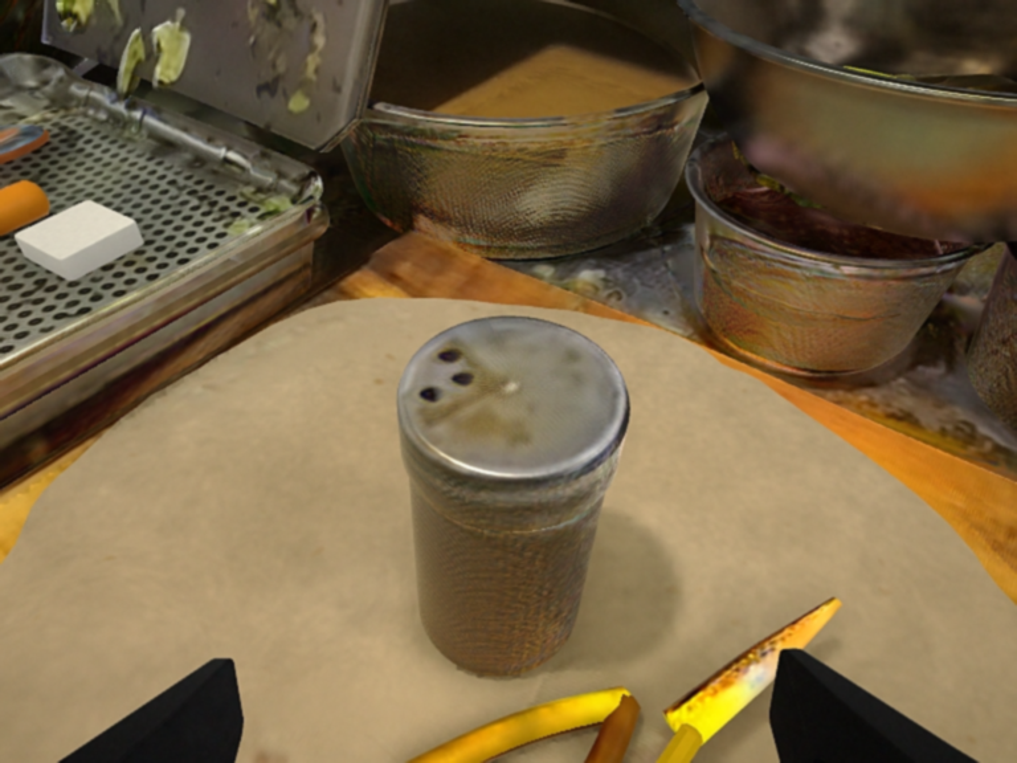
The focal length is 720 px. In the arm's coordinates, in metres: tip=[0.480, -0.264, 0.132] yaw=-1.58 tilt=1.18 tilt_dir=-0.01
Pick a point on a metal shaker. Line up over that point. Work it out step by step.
Metal shaker: pixel (484, 508)
Where the gripper would land: below the picture
Gap right in the picture ≈ -0.006 m
Gap up in the picture ≈ 0.061 m
Picture right, in the arm's axes = (cos(yaw), sin(yaw)) = (cos(-1.58), sin(-1.58)) = (-0.009, -1.000)
Picture up, in the arm's axes = (-sin(yaw), cos(yaw)) = (1.000, -0.009)
Move = gap right * picture right + gap up * picture up = -0.006 * (-0.009, -1.000) + 0.061 * (1.000, -0.009) = (0.061, 0.005) m
New position = tip + move = (0.480, -0.264) + (0.061, 0.005) = (0.541, -0.259) m
Distance to move = sqrt(0.061^2 + 0.005^2) = 0.061 m
Lined up to begin with (within 0.02 m)? 0.061 >= 0.02, so no
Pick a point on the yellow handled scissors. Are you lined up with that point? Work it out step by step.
Yellow handled scissors: pixel (469, 749)
Where the gripper would land: below the picture
Gap right in the picture ≈ -0.011 m
Gap up in the picture ≈ 0.036 m
Picture right, in the arm's axes = (cos(yaw), sin(yaw)) = (cos(-1.58), sin(-1.58)) = (-0.009, -1.000)
Picture up, in the arm's axes = (-sin(yaw), cos(yaw)) = (1.000, -0.009)
Move = gap right * picture right + gap up * picture up = -0.011 * (-0.009, -1.000) + 0.036 * (1.000, -0.009) = (0.036, 0.011) m
New position = tip + move = (0.480, -0.264) + (0.036, 0.011) = (0.516, -0.253) m
Distance to move = sqrt(0.036^2 + 0.011^2) = 0.038 m
Lined up (within 0.02 m)? 0.038 >= 0.02, so no
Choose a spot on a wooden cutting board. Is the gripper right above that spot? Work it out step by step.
Wooden cutting board: pixel (968, 496)
Where the gripper would land: below the picture
Gap right in the picture ≈ 0.203 m
Gap up in the picture ≈ 0.146 m
Picture right, in the arm's axes = (cos(yaw), sin(yaw)) = (cos(-1.58), sin(-1.58)) = (-0.009, -1.000)
Picture up, in the arm's axes = (-sin(yaw), cos(yaw)) = (1.000, -0.009)
Move = gap right * picture right + gap up * picture up = 0.203 * (-0.009, -1.000) + 0.146 * (1.000, -0.009) = (0.144, -0.204) m
New position = tip + move = (0.480, -0.264) + (0.144, -0.204) = (0.624, -0.468) m
Distance to move = sqrt(0.144^2 + (-0.204)^2) = 0.250 m
Lined up (within 0.02 m)? 0.250 >= 0.02, so no
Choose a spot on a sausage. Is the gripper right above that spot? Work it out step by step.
Sausage: pixel (15, 203)
Where the gripper would land: below the picture
Gap right in the picture ≈ -0.261 m
Gap up in the picture ≈ 0.294 m
Picture right, in the arm's axes = (cos(yaw), sin(yaw)) = (cos(-1.58), sin(-1.58)) = (-0.009, -1.000)
Picture up, in the arm's axes = (-sin(yaw), cos(yaw)) = (1.000, -0.009)
Move = gap right * picture right + gap up * picture up = -0.261 * (-0.009, -1.000) + 0.294 * (1.000, -0.009) = (0.296, 0.258) m
New position = tip + move = (0.480, -0.264) + (0.296, 0.258) = (0.776, -0.006) m
Distance to move = sqrt(0.296^2 + 0.258^2) = 0.393 m
Lined up (within 0.02 m)? 0.393 >= 0.02, so no
